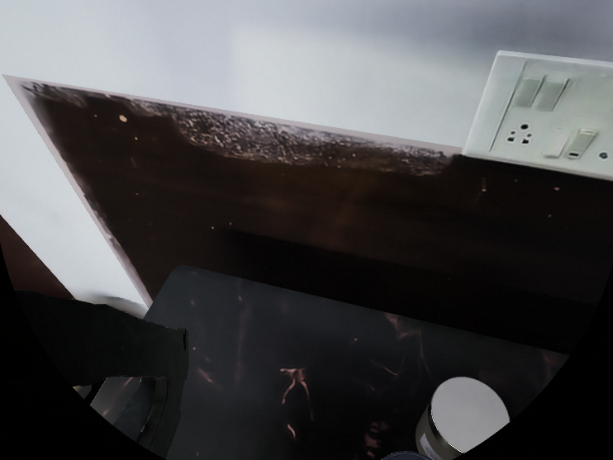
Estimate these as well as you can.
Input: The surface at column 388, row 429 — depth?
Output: Around 20.5 inches
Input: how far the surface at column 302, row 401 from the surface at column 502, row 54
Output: Around 19.0 inches
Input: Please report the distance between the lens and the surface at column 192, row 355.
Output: Around 23.5 inches
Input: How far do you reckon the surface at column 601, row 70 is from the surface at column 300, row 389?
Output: Around 20.2 inches
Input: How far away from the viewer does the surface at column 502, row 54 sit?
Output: Around 17.5 inches
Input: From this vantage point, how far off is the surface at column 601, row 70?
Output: Around 16.8 inches
